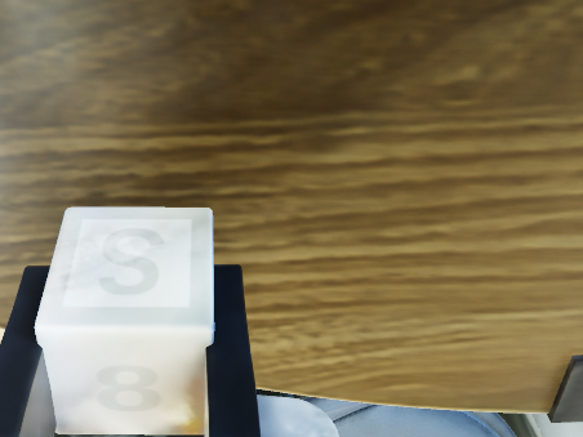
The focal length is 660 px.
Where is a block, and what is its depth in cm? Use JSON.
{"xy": [102, 280], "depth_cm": 11.2}
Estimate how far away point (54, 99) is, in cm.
14.0
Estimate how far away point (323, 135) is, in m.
0.145
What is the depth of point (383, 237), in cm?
16.0
